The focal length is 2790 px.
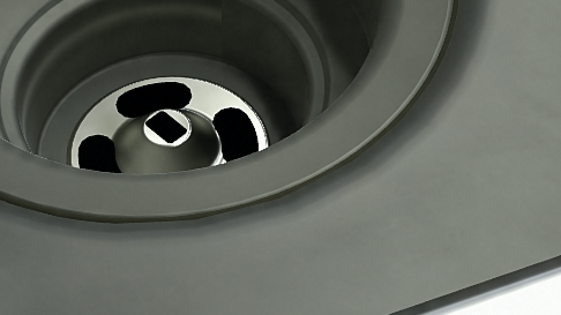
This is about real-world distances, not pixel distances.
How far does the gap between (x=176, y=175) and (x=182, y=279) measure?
27 millimetres

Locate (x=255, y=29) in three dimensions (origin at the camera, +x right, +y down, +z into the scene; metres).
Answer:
(-0.005, -0.026, 0.567)

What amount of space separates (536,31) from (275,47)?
73 millimetres

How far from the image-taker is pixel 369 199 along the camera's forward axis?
48.7cm

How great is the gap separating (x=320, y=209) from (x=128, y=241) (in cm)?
3.4

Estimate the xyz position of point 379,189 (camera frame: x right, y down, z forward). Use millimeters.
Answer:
(17, 6, 488)

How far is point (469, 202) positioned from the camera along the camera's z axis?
485mm

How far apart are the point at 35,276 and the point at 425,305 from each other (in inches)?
6.80

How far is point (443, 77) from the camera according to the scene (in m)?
0.51

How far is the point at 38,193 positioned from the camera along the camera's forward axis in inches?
19.42

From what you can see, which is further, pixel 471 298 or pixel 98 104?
pixel 98 104

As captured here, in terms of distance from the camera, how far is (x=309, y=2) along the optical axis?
559 mm

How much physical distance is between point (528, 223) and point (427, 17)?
0.05m

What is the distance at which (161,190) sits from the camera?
1.619ft

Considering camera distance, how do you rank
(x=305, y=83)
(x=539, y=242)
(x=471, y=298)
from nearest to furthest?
1. (x=471, y=298)
2. (x=539, y=242)
3. (x=305, y=83)

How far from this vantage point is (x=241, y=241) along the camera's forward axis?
0.48 meters

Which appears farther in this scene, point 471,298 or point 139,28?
point 139,28

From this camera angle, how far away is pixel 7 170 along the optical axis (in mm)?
497

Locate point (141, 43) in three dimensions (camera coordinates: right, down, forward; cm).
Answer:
(-2.9, -2.4, 57.8)

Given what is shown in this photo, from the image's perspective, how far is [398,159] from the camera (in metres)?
0.49

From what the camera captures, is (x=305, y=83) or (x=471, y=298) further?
(x=305, y=83)

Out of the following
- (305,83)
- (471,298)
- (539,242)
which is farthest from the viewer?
(305,83)

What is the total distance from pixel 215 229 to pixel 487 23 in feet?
0.22
